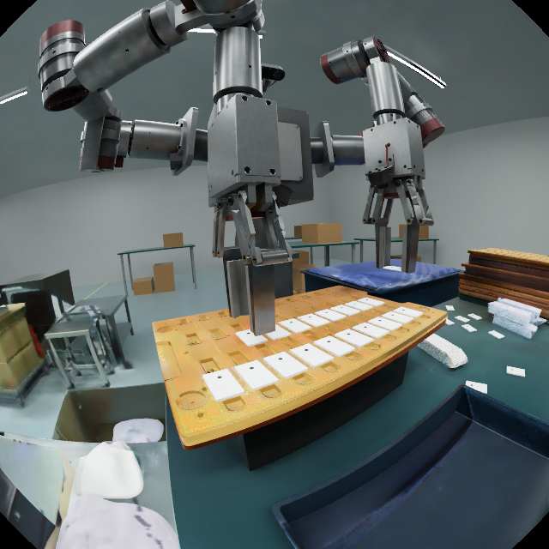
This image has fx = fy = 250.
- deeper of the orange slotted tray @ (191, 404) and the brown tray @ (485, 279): the brown tray
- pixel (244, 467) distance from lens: 18.7 centimeters
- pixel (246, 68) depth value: 18.2 centimeters
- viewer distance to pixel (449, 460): 14.9 centimeters
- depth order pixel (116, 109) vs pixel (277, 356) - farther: pixel (116, 109)
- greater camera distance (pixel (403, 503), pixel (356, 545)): pixel (403, 503)
